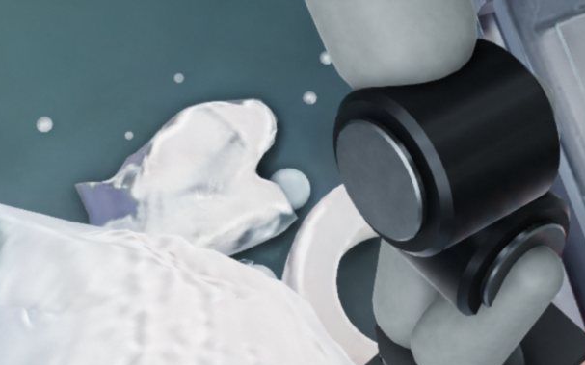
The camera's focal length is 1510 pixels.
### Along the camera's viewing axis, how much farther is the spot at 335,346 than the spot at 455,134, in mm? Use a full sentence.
The camera's distance to the spot at 335,346 is greater than its distance to the spot at 455,134 by 264 mm.

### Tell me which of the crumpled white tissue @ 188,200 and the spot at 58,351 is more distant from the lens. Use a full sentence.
Of the crumpled white tissue @ 188,200 and the spot at 58,351, the more remote from the camera is the crumpled white tissue @ 188,200.

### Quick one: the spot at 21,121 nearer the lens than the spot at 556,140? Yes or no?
No.

